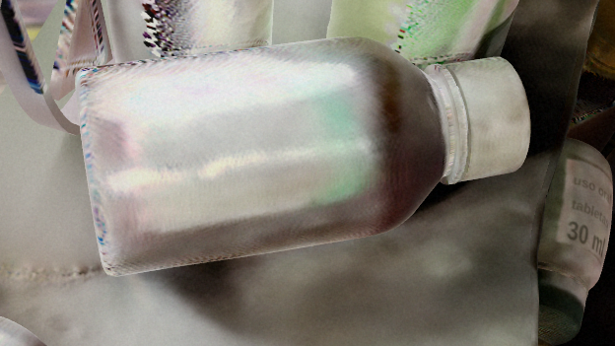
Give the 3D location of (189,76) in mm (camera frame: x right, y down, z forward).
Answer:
(-27, -22, 232)

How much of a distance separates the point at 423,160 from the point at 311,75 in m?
0.033

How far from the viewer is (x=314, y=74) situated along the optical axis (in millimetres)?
234

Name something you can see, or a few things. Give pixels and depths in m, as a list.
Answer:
- silvery bottle (158,130): 0.224 m

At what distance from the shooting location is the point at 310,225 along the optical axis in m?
0.237

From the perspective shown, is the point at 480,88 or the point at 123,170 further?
the point at 480,88

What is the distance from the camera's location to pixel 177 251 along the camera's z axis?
234mm

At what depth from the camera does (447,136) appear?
24.6cm

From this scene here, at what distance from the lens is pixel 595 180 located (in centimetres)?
46.6

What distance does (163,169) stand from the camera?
223 millimetres

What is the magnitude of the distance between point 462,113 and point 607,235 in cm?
24.5

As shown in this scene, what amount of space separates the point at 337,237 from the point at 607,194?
26.0cm

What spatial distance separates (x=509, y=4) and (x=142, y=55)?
0.313 feet

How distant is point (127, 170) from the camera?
0.222m

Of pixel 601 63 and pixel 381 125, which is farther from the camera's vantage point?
pixel 601 63

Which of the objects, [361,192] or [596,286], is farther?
[596,286]

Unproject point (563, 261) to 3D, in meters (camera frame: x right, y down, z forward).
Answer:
(0.114, 0.040, 0.446)

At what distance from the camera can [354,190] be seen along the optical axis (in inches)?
9.20
